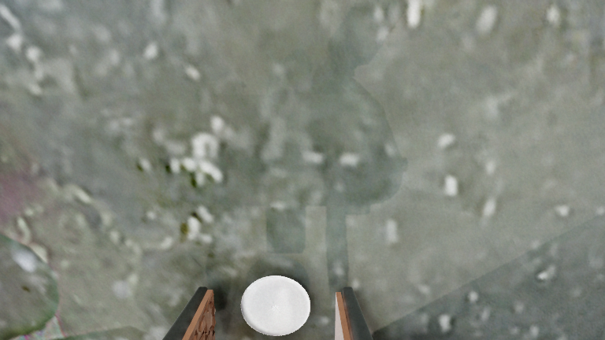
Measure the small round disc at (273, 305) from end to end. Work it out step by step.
Physical size: about 2.7 cm
Opposite edges: (241, 305), (310, 305)
Size in pixels = 310 - 241 = 69 px
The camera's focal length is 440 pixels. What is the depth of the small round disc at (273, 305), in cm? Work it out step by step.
Distance from the camera = focal length * physical size / size in pixels = 440 * 2.7 / 69 = 17.2 cm
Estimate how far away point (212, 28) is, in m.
0.145
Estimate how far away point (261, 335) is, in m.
0.187
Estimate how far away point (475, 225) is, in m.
0.170
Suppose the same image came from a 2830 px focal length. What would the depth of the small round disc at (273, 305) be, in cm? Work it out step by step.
Distance from the camera = focal length * physical size / size in pixels = 2830 * 2.7 / 69 = 110.7 cm
